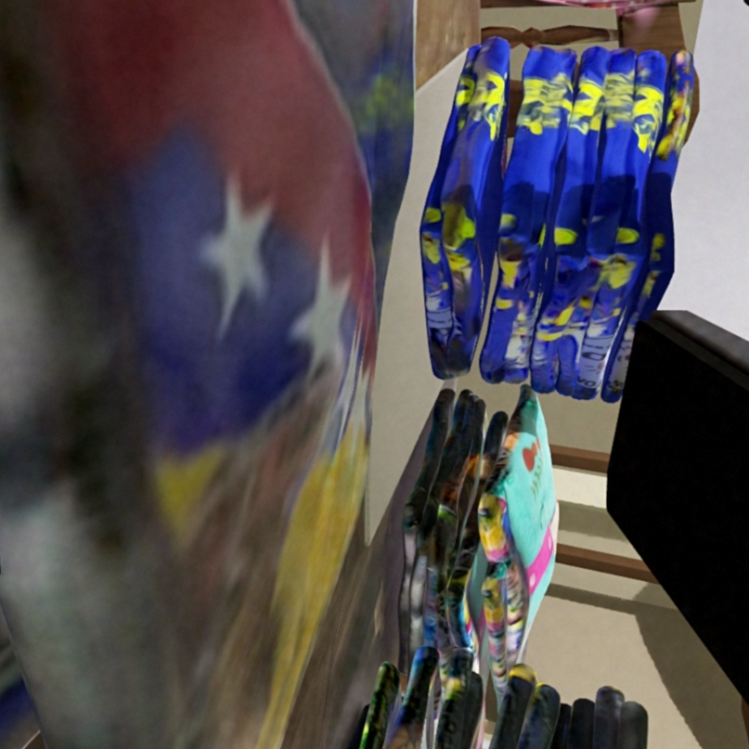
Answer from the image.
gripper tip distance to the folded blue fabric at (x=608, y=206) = 15.9 in
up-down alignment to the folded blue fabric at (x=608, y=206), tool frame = down: 1.1 in
